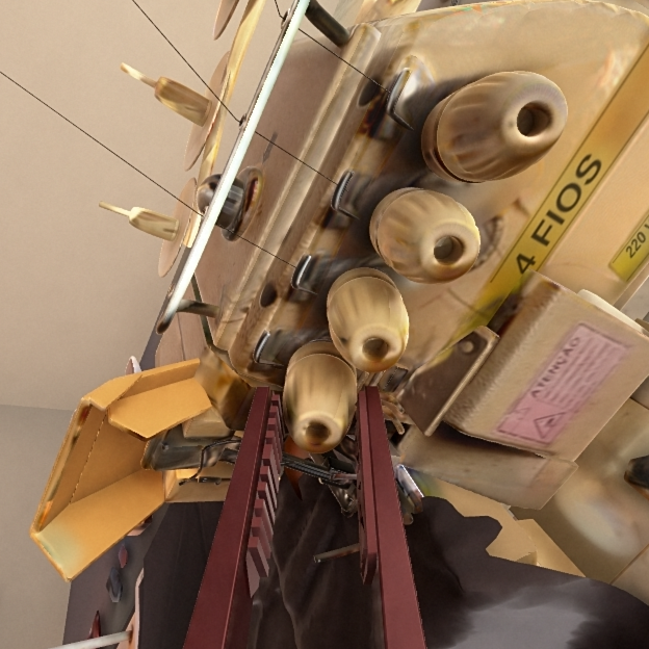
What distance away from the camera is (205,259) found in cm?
18.9

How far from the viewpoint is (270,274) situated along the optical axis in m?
0.135

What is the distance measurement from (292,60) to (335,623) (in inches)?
10.34

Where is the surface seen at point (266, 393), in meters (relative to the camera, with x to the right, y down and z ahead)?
(-0.017, 0.020, 0.111)

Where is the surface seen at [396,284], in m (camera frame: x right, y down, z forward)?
(0.027, -0.015, 0.138)

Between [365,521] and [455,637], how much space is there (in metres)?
0.115

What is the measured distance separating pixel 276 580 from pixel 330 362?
35.1cm

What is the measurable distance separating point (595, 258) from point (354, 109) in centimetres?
13.2

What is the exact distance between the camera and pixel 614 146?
13.5 cm

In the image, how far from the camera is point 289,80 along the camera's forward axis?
0.153m

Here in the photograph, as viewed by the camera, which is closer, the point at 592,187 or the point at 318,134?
the point at 318,134

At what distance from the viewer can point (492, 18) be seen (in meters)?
0.105

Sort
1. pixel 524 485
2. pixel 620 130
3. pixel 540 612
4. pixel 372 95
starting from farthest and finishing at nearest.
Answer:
pixel 524 485, pixel 540 612, pixel 620 130, pixel 372 95

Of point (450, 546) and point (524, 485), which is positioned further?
point (524, 485)

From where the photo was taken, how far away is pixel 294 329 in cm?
13.7

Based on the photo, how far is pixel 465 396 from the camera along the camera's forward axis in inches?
6.50

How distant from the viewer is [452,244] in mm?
89

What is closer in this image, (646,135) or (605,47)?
(605,47)

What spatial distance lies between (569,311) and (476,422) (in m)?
0.061

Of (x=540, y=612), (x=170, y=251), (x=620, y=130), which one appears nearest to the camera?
(x=620, y=130)

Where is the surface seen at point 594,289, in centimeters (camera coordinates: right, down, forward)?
(13.4, -1.8, 18.0)

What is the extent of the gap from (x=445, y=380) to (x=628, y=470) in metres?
0.185

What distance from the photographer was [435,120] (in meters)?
0.099
